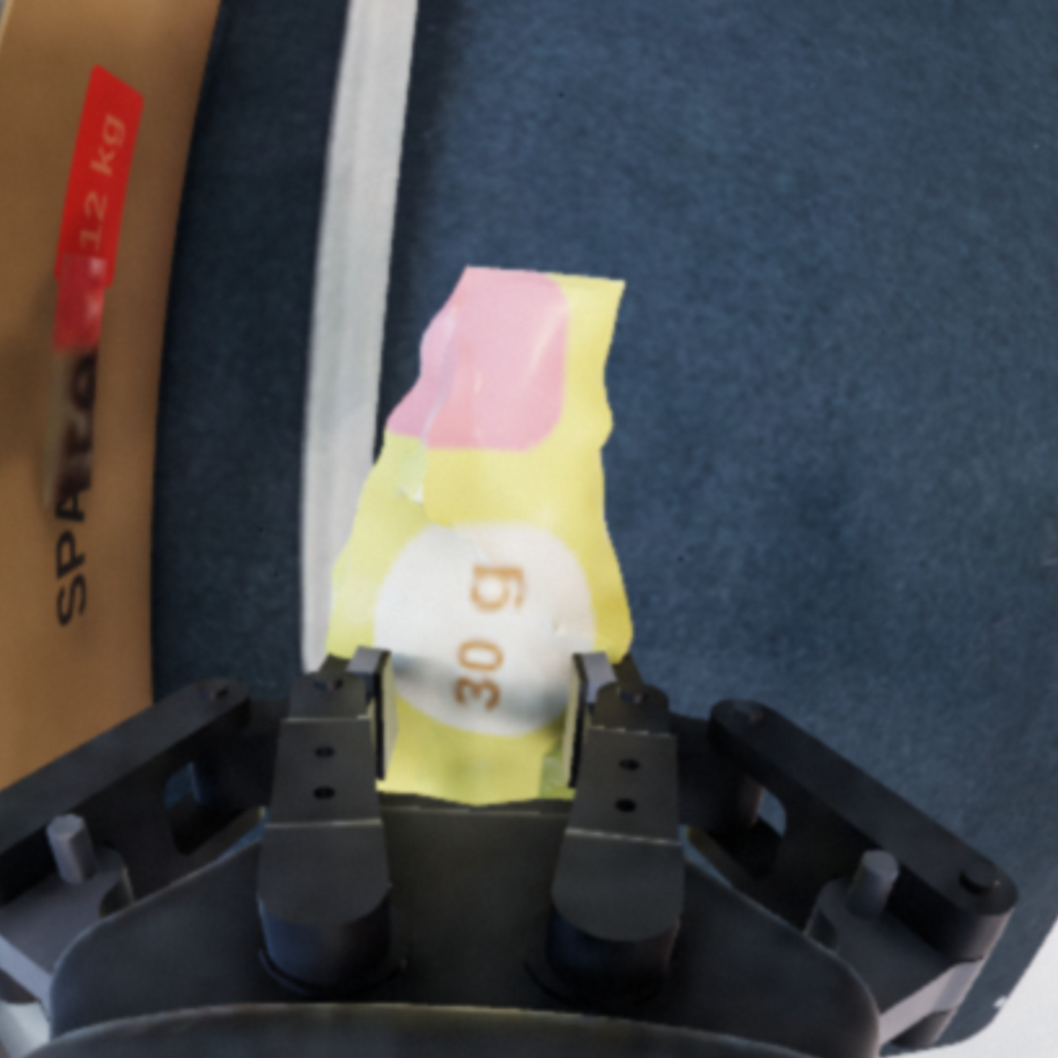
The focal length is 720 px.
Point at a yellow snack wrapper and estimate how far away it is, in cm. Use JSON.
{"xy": [457, 574], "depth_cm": 12.8}
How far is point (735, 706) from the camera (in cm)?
10.7
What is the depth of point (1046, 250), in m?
0.301
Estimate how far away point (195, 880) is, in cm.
7.1
